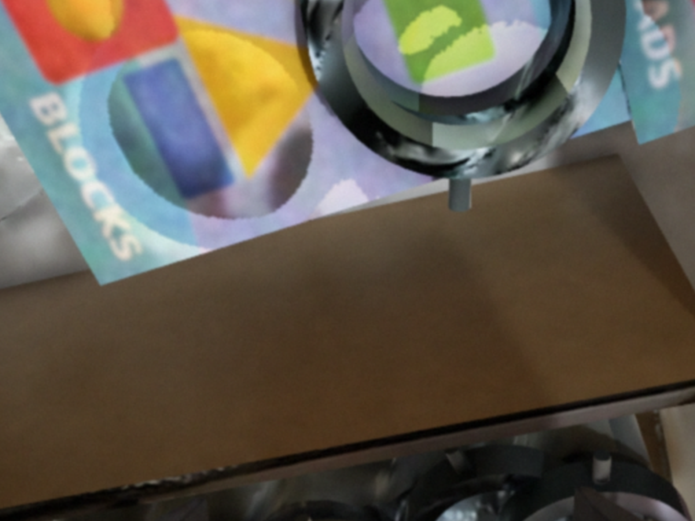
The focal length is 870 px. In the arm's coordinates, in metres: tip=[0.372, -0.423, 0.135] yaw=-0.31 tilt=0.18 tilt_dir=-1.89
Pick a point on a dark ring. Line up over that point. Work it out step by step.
Dark ring: pixel (514, 99)
Where the gripper would land: (400, 182)
Error right in the image: about 0.026 m
Error up in the image: about 0.074 m
Image right, in the arm's axes = (cos(yaw), sin(yaw)) = (cos(-0.31), sin(-0.31)) = (0.952, -0.305)
Image up, in the arm's axes = (-sin(yaw), cos(yaw)) = (0.305, 0.952)
Move = error right * image right + error up * image up = 0.026 * (0.952, -0.305) + 0.074 * (0.305, 0.952) = (0.047, 0.063) m
Target = tip + move = (0.372, -0.423) + (0.047, 0.063) = (0.419, -0.360) m
Length of the move = sqrt(0.047^2 + 0.063^2) = 0.079 m
Lined up to begin with (within 0.02 m)? 0.079 >= 0.02, so no
